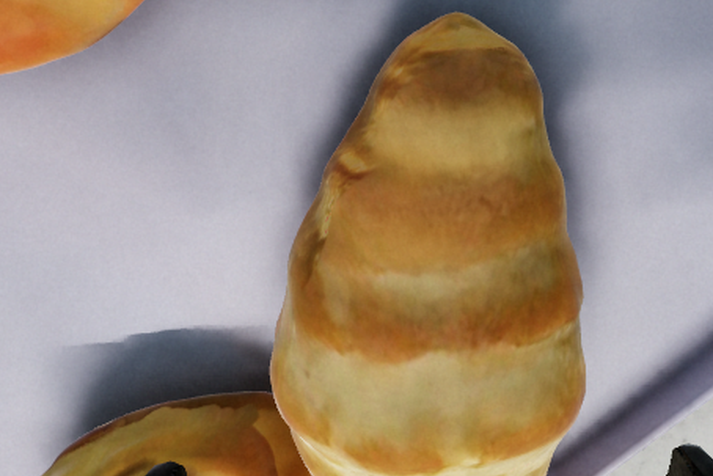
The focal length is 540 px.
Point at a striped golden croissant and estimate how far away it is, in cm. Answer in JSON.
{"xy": [437, 413], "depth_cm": 9.5}
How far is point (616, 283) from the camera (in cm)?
13.7
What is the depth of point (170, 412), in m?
0.14
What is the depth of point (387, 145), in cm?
9.9
